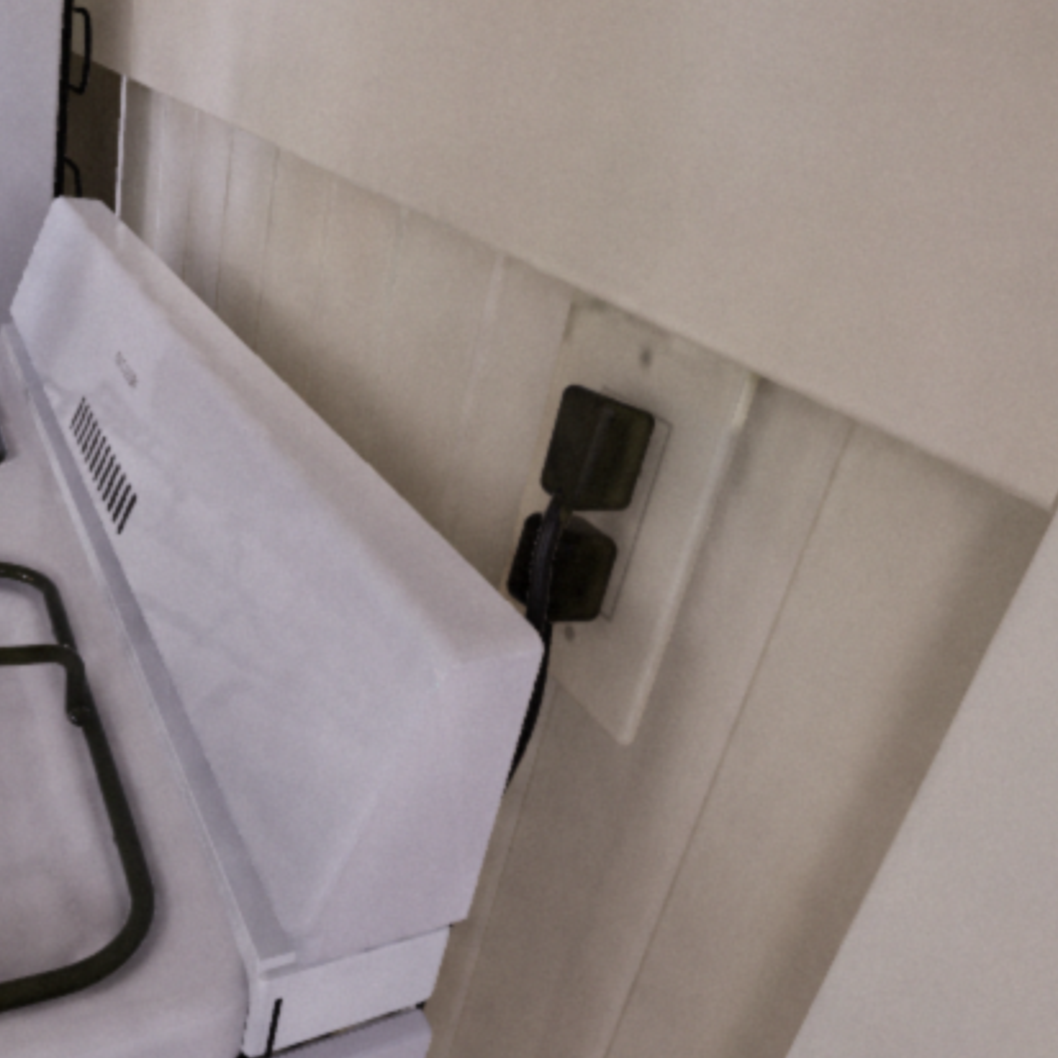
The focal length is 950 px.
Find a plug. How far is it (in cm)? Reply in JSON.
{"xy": [591, 424], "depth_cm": 27.6}
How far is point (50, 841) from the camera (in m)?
0.315
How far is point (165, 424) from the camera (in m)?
0.409
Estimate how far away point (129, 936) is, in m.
0.259
